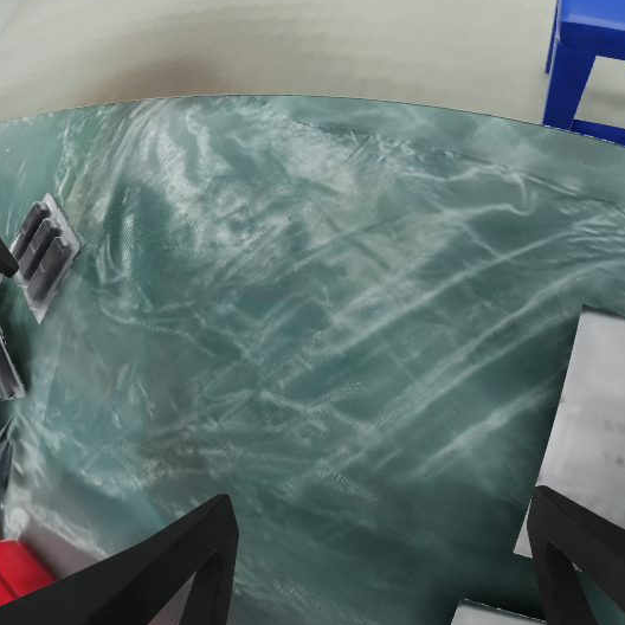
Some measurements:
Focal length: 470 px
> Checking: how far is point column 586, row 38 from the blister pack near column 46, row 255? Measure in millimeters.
683 millimeters.
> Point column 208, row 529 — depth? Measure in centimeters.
9 centimeters.
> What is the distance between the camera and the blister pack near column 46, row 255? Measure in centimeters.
28 centimeters.
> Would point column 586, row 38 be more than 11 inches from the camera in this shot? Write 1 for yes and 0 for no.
1
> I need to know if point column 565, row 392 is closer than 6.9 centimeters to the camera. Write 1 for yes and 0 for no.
0
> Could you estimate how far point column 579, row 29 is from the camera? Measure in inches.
19 inches.
